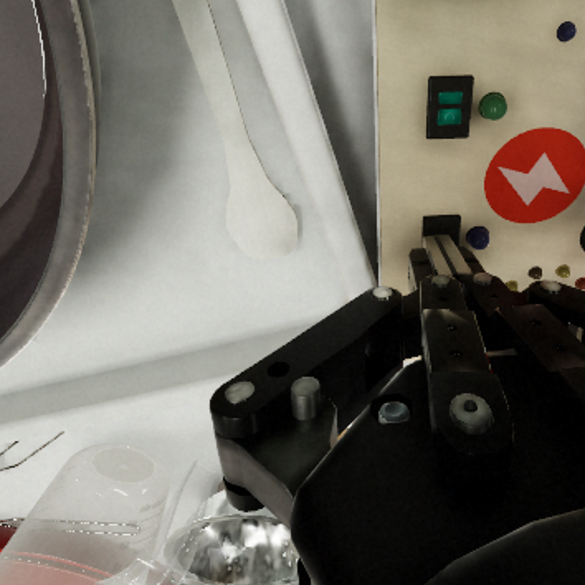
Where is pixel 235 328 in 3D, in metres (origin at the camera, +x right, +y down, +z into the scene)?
(-0.022, 0.012, 0.238)

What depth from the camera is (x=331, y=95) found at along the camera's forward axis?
156 mm

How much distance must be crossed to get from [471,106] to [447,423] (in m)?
0.109

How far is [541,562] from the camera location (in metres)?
0.035

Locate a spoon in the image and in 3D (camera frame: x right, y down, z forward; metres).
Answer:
[252,210], at (-0.013, -0.041, 0.188)

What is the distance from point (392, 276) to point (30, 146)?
0.509 feet

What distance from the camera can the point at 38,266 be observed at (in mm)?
191

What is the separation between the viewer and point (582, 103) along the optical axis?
0.381 feet

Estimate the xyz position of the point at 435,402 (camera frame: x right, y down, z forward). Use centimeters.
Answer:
(2.6, 1.7, 7.1)

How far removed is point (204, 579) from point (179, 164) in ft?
0.963

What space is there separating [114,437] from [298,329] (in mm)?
162

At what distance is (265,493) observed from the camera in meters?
0.089

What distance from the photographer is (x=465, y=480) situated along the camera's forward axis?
0.217 ft

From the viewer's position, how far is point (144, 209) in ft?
0.648

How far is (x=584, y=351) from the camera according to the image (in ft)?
0.257
